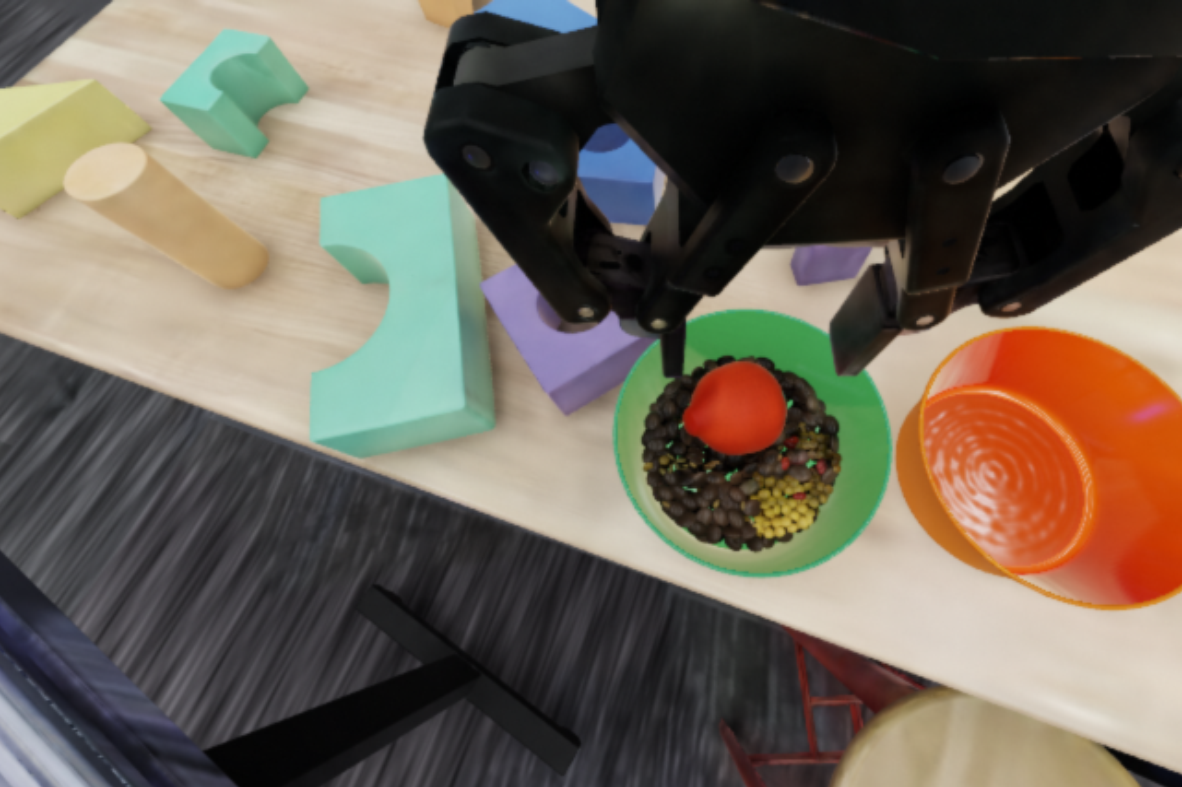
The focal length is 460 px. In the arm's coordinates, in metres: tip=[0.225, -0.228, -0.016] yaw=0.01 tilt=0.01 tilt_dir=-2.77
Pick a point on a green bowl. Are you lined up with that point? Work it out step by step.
Green bowl: at (780, 330)
Spot straight below the gripper: (742, 389)
Error right in the image ≈ 0.022 m
Error up in the image ≈ 0.036 m
Image right, in the arm's axes = (cos(yaw), sin(yaw)) = (cos(0.01), sin(0.01)) = (1.000, 0.010)
Image up, in the arm's axes = (-sin(yaw), cos(yaw)) = (-0.010, 1.000)
Move = error right × image right + error up × image up = 0.022 × (1.000, 0.010) + 0.036 × (-0.010, 1.000) = (0.022, 0.036) m
Target = tip + move = (0.225, -0.228) + (0.022, 0.036) = (0.247, -0.192) m
Length of the move = √(0.022² + 0.036²) = 0.042 m
Lined up (within 0.02 m)? 0.042 ≥ 0.02, so no
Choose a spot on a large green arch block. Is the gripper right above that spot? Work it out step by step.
Large green arch block: at (443, 384)
Spot straight below the gripper: (742, 389)
Error right in the image ≈ -0.143 m
Error up in the image ≈ 0.011 m
Image right, in the arm's axes = (cos(yaw), sin(yaw)) = (cos(0.01), sin(0.01)) = (1.000, 0.010)
Image up, in the arm's axes = (-sin(yaw), cos(yaw)) = (-0.010, 1.000)
Move = error right × image right + error up × image up = -0.143 × (1.000, 0.010) + 0.011 × (-0.010, 1.000) = (-0.143, 0.010) m
Target = tip + move = (0.225, -0.228) + (-0.143, 0.010) = (0.082, -0.218) m
Length of the move = √((-0.143)² + 0.010²) = 0.143 m
Lined up (within 0.02 m)? 0.143 ≥ 0.02, so no
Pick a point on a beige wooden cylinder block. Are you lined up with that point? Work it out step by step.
Beige wooden cylinder block: at (190, 218)
Spot straight below the gripper: (742, 389)
Error right in the image ≈ -0.293 m
Error up in the image ≈ 0.107 m
Image right, in the arm's axes = (cos(yaw), sin(yaw)) = (cos(0.01), sin(0.01)) = (1.000, 0.010)
Image up, in the arm's axes = (-sin(yaw), cos(yaw)) = (-0.010, 1.000)
Move = error right × image right + error up × image up = -0.293 × (1.000, 0.010) + 0.107 × (-0.010, 1.000) = (-0.294, 0.104) m
Target = tip + move = (0.225, -0.228) + (-0.294, 0.104) = (-0.069, -0.124) m
Length of the move = √((-0.294)² + 0.104²) = 0.312 m
Lined up (within 0.02 m)? 0.312 ≥ 0.02, so no
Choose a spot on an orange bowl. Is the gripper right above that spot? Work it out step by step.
Orange bowl: at (1136, 520)
Spot straight below the gripper: (742, 389)
Error right in the image ≈ 0.178 m
Error up in the image ≈ -0.055 m
Image right, in the arm's axes = (cos(yaw), sin(yaw)) = (cos(0.01), sin(0.01)) = (1.000, 0.010)
Image up, in the arm's axes = (-sin(yaw), cos(yaw)) = (-0.010, 1.000)
Move = error right × image right + error up × image up = 0.178 × (1.000, 0.010) + (-0.055) × (-0.010, 1.000) = (0.179, -0.053) m
Target = tip + move = (0.225, -0.228) + (0.179, -0.053) = (0.404, -0.281) m
Length of the move = √(0.179² + (-0.053)²) = 0.187 m
Lined up (within 0.02 m)? 0.187 ≥ 0.02, so no
